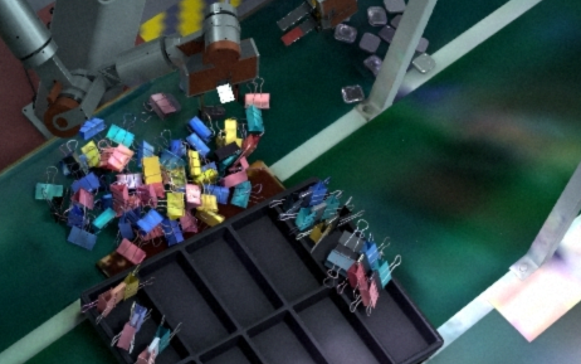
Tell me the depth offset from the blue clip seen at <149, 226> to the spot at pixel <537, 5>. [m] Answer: The gap is 0.61 metres.
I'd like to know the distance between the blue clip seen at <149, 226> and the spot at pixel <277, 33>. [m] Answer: That's roughly 0.63 metres.
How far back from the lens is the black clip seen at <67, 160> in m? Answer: Approximately 4.08 metres.
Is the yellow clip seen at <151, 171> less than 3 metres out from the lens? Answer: no
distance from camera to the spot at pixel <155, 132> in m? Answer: Looks like 4.21 metres.
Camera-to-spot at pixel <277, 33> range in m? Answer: Approximately 4.41 metres.
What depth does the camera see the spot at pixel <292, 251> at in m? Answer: It's 4.09 metres away.
